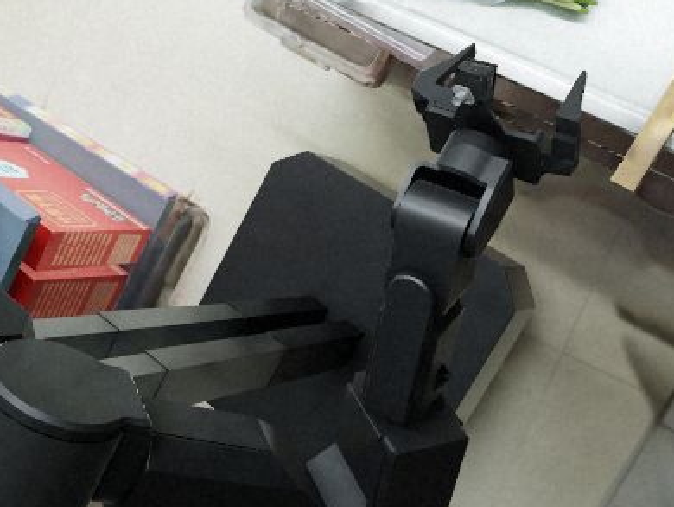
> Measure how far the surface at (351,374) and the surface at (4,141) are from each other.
It's about 1.17 m.
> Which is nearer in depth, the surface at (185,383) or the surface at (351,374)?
The surface at (185,383) is nearer.
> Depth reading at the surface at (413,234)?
The surface at (413,234) sits about 0.68 m away.
